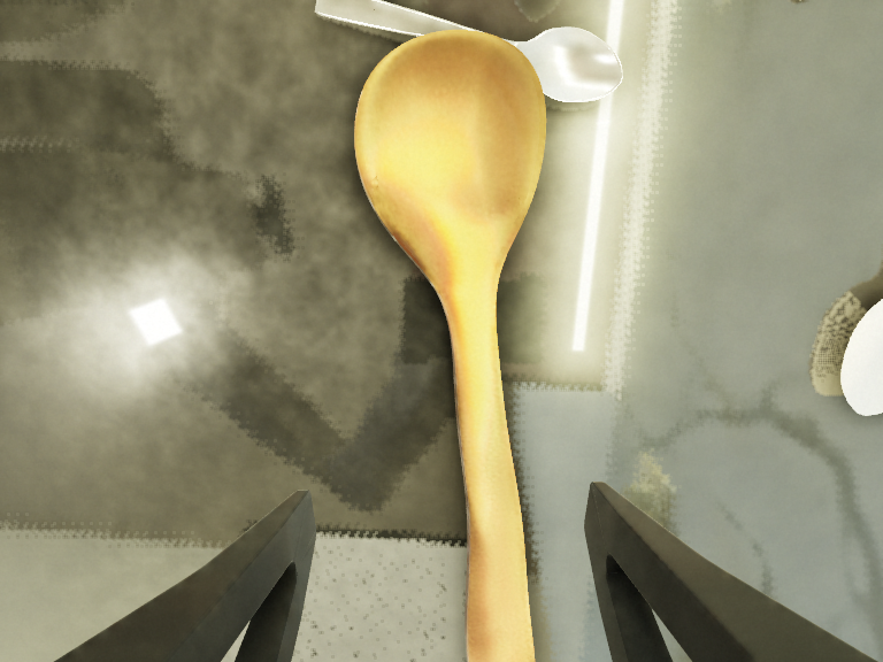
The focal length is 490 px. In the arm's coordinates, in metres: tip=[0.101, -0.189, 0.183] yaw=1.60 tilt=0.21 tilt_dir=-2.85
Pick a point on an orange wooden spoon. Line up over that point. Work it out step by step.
Orange wooden spoon: at (477, 121)
Going straight down, the gripper lands at: (460, 379)
Offset right in the picture: about 0.006 m
Offset up in the picture: about 0.097 m
Picture right, in the arm's axes = (cos(yaw), sin(yaw)) = (cos(1.60), sin(1.60)) = (-0.029, 1.000)
Picture up, in the arm's axes = (-sin(yaw), cos(yaw)) = (-1.000, -0.029)
Move = offset right * picture right + offset up * picture up = 0.006 * (-0.029, 1.000) + 0.097 * (-1.000, -0.029) = (-0.097, 0.003) m
New position = tip + move = (0.101, -0.189) + (-0.097, 0.003) = (0.004, -0.186) m
Distance to move = sqrt((-0.097)^2 + 0.003^2) = 0.097 m
Lined up to begin with (within 0.02 m)? 0.097 >= 0.02, so no
